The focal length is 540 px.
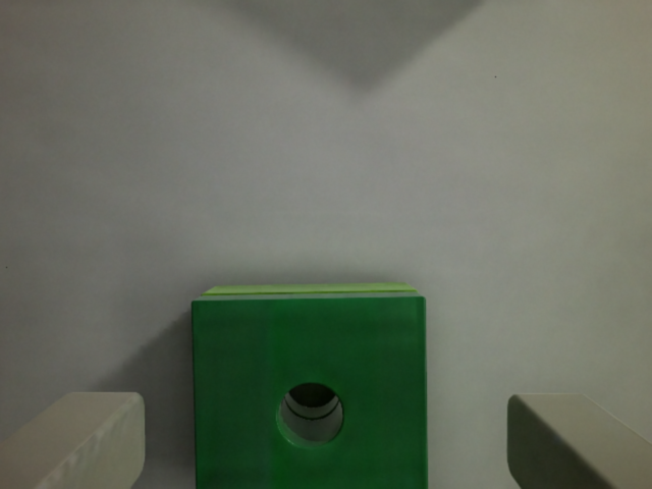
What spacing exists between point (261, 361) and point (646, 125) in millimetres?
135

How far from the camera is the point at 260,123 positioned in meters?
0.166

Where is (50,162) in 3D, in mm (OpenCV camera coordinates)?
(-84, -25, 166)

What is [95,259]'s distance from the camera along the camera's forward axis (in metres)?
0.167

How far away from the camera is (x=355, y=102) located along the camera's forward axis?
16.6 centimetres

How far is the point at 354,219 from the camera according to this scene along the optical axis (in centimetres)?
16.7

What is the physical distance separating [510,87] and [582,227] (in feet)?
0.158

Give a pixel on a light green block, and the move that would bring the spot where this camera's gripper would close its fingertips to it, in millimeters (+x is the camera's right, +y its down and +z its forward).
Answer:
(403, 286), offset (22, -29, 36)

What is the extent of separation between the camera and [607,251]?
168mm

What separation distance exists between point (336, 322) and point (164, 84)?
9.0 centimetres

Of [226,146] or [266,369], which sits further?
[226,146]

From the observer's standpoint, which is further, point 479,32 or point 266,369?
point 479,32

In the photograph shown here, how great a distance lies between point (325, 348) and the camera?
13.8cm

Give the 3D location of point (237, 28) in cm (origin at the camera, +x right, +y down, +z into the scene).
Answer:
(-2.7, -6.6, 16.5)

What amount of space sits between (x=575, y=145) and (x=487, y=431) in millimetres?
92

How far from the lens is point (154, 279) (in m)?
0.168

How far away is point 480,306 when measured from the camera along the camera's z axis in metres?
0.168
